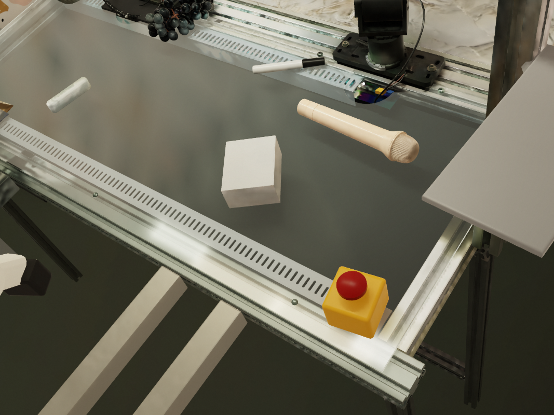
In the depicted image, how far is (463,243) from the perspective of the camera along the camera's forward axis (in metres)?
0.913

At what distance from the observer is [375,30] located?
108.6cm

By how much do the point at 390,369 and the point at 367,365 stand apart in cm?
3.0

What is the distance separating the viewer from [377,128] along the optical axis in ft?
3.349

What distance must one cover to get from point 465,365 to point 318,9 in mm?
807

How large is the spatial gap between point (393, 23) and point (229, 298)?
54.4cm

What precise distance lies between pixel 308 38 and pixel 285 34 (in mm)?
57

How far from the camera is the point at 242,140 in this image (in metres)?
1.058

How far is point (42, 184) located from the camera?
1.192 meters

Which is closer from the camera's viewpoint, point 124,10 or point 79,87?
point 79,87

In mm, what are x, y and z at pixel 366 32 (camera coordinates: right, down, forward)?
(153, -299, 1087)

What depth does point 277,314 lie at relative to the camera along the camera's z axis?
0.917m

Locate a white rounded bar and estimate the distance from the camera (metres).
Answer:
[79,88], 1.285 metres

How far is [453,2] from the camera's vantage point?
1216 millimetres

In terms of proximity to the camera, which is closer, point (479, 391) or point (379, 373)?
point (379, 373)

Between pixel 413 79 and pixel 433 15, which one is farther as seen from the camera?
pixel 433 15

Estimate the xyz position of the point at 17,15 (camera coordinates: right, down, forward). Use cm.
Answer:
(-63.2, -46.8, 155.7)

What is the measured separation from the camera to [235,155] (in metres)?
1.041
